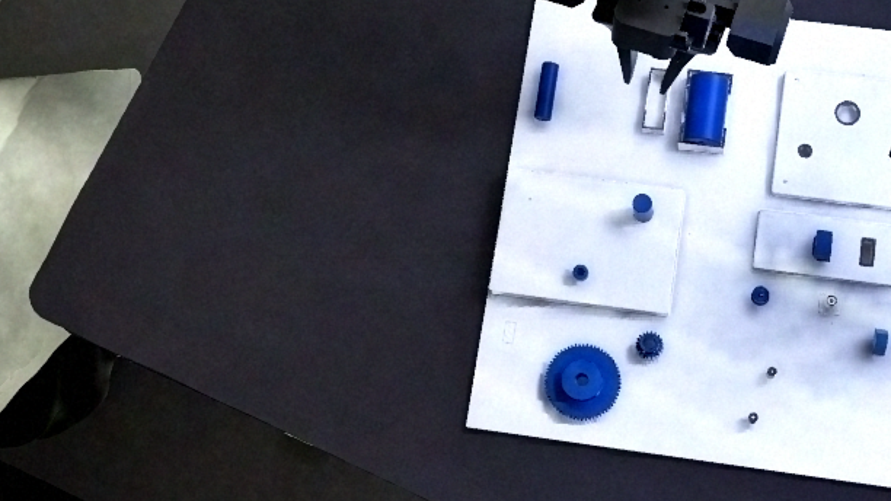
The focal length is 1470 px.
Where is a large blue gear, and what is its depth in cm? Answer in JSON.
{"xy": [562, 379], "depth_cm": 118.6}
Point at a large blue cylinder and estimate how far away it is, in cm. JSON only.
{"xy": [705, 115], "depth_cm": 122.2}
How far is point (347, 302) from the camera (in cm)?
124.1
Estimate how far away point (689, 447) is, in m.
1.185
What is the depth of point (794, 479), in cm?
118.0
